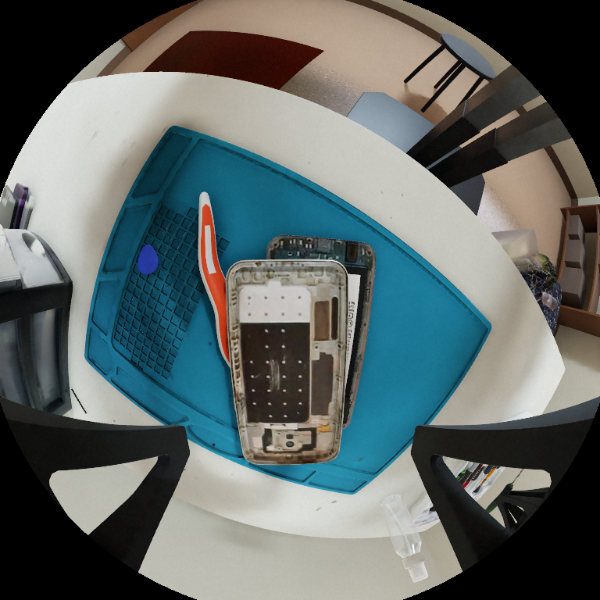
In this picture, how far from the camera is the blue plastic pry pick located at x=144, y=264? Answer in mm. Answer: The depth is 128 millimetres.
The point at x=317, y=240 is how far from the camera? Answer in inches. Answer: The depth is 5.1 inches.
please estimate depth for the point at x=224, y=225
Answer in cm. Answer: I'd estimate 12.8 centimetres.
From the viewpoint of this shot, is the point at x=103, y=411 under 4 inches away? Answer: No.
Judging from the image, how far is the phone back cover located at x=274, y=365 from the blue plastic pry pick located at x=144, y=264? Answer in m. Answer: I'd say 0.116 metres.
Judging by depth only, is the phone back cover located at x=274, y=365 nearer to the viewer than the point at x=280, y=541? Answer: Yes.
